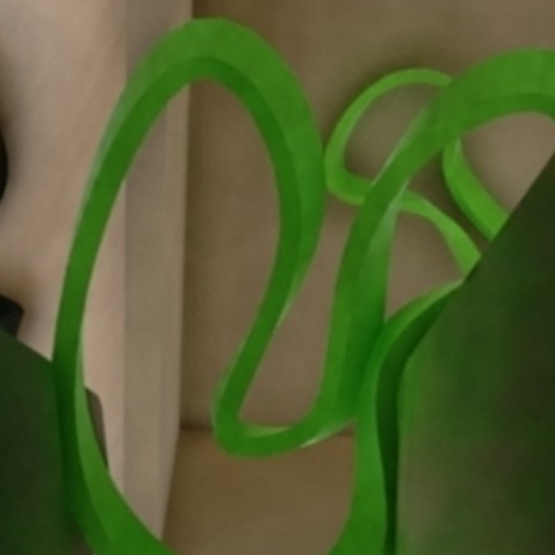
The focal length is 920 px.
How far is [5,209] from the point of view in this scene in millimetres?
163

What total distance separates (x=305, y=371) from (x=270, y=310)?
0.326 feet

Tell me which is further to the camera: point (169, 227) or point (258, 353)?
point (169, 227)

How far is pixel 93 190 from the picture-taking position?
0.211 feet

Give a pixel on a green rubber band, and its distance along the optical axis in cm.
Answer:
[536,76], 6.5 cm

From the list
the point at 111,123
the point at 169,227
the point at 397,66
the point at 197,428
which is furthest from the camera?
the point at 197,428

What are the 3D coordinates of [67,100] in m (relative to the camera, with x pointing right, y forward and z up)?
(-0.035, 0.155, 0.030)

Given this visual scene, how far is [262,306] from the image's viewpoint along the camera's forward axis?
7.3 centimetres

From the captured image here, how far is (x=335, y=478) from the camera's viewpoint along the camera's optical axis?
0.164m

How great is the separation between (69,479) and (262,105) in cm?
3.2

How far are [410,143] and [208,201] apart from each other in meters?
0.096

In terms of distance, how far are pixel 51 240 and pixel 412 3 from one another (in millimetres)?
75

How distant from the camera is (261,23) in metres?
0.147

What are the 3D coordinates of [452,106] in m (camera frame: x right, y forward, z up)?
(0.012, 0.065, 0.012)

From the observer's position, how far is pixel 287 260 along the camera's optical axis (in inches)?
2.80

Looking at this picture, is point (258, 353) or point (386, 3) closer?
point (258, 353)

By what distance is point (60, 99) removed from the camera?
15.5cm

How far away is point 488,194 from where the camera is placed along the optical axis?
158 mm
